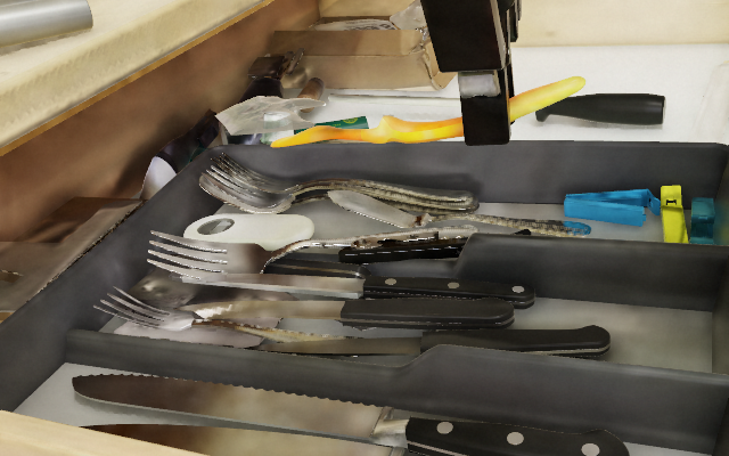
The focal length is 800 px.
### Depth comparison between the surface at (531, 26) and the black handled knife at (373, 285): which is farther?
surface at (531, 26)

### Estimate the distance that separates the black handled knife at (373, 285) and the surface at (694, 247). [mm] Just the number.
185

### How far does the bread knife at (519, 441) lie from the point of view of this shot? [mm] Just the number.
363

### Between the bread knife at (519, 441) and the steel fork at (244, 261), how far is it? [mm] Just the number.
246

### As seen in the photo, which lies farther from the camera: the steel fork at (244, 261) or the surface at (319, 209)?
surface at (319, 209)

